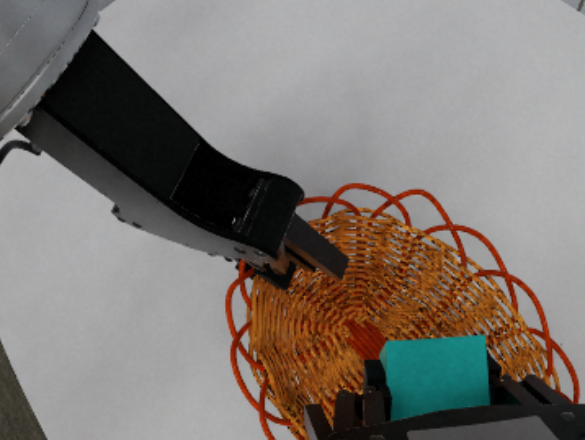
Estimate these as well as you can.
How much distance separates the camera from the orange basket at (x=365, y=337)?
approximately 22.1 cm
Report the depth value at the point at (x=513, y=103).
approximately 34.1 cm
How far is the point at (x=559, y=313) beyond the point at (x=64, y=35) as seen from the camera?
approximately 18.2 cm
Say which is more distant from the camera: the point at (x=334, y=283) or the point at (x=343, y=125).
the point at (x=343, y=125)
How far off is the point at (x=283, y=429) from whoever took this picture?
approximately 27.8 cm
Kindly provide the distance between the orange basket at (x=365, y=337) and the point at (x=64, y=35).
approximately 18.5 cm
